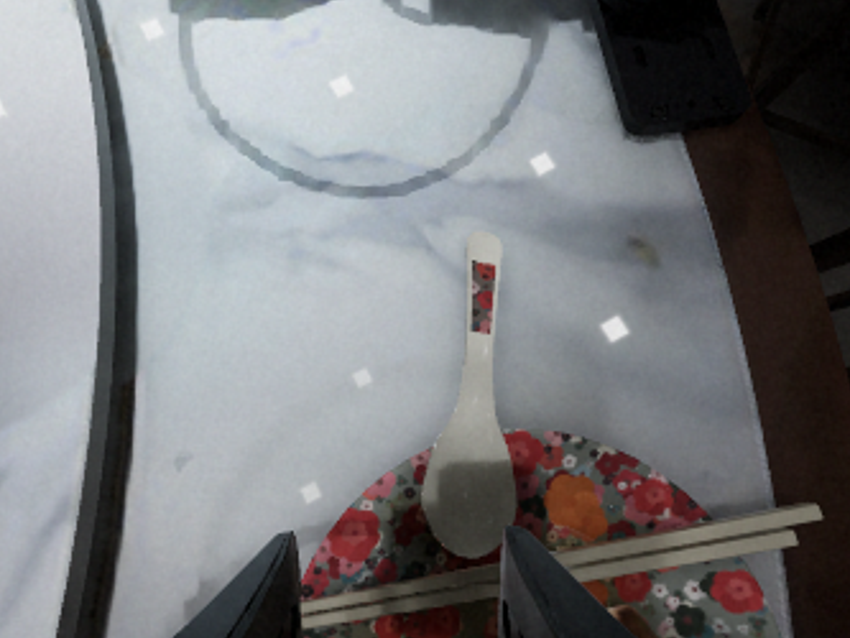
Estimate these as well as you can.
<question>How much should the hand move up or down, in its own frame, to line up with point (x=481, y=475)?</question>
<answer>Down 6.2 cm.</answer>
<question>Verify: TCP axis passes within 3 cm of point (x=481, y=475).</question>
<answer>No.</answer>
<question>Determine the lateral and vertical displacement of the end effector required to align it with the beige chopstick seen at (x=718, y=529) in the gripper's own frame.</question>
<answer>Right 13.7 cm / down 7.8 cm.</answer>
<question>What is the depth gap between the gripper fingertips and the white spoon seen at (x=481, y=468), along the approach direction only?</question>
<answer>10.7 cm.</answer>
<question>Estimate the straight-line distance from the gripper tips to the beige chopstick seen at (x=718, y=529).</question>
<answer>18.0 cm.</answer>
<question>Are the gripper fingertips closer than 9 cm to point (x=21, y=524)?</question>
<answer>No.</answer>
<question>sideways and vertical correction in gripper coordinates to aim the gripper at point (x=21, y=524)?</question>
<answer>Left 15.9 cm / down 7.5 cm.</answer>
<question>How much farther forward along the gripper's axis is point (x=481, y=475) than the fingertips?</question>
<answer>10.4 cm.</answer>
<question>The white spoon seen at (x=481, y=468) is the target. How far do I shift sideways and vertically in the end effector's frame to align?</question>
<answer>Right 3.8 cm / down 5.9 cm.</answer>
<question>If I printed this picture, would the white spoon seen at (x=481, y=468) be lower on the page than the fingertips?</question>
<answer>No.</answer>
